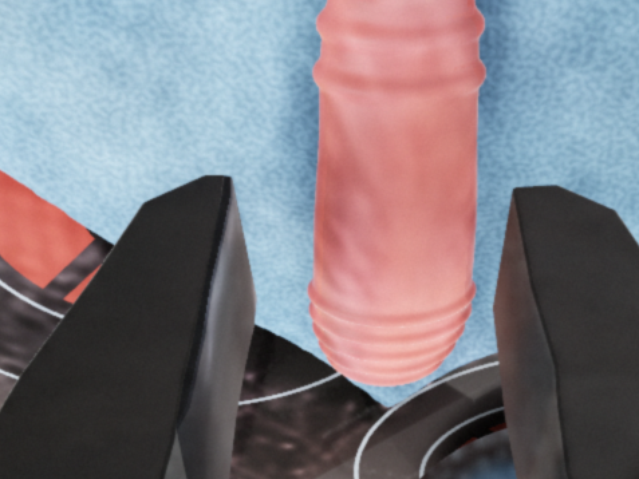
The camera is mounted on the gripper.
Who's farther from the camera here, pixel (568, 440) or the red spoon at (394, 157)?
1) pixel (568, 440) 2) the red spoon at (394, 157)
2) the red spoon at (394, 157)
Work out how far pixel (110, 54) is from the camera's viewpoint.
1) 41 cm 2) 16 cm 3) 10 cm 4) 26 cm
3) 10 cm
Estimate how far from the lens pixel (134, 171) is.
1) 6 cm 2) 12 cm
2) 12 cm
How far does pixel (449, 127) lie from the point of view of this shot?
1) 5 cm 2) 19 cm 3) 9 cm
3) 9 cm
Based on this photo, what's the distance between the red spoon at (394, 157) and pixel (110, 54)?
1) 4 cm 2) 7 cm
1) 4 cm
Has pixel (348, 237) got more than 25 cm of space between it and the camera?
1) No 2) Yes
1) No
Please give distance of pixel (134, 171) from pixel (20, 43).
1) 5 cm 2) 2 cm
2) 2 cm
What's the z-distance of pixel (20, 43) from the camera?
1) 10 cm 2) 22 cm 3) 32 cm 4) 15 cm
1) 10 cm
